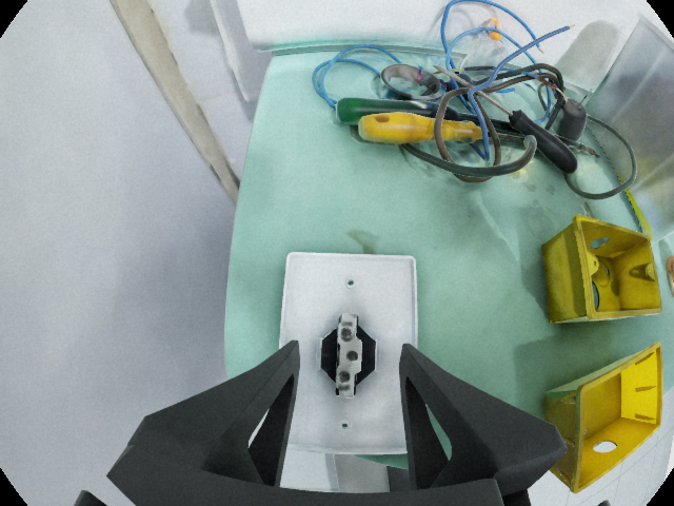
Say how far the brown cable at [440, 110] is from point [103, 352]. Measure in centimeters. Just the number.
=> 50.6
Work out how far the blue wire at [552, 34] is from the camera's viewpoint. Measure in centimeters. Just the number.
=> 11.8
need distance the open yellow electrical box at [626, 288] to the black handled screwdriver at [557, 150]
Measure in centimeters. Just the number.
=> 13.5
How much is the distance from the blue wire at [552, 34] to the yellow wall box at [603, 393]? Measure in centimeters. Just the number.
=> 28.4
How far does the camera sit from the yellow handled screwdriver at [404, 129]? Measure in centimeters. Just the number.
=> 17.9
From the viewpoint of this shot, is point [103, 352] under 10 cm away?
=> No.
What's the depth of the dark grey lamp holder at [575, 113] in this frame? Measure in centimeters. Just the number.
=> 17.8
